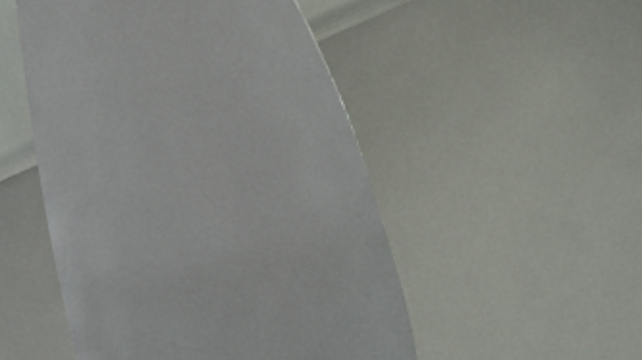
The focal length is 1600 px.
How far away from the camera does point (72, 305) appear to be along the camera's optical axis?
6.9cm

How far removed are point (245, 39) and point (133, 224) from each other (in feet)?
0.035

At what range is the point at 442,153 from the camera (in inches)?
12.10

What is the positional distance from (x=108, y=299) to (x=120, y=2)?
1.7 centimetres

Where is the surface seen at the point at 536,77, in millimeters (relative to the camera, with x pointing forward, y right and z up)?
(314, 42, 20)

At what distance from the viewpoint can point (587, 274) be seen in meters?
0.300

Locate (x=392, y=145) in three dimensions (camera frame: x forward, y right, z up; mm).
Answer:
(308, 14, 7)

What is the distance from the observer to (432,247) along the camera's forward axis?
0.301 meters

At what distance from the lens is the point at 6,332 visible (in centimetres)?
29.2

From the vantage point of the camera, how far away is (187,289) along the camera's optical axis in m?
0.070

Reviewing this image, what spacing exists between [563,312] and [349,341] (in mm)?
226

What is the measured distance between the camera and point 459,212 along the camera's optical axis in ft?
0.995

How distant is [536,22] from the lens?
31.8cm

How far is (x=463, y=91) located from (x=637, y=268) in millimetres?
47

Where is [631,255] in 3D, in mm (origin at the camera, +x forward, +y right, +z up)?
(302, 58, -14)

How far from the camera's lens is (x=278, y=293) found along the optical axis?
72 millimetres

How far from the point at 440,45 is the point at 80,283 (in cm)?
25.2
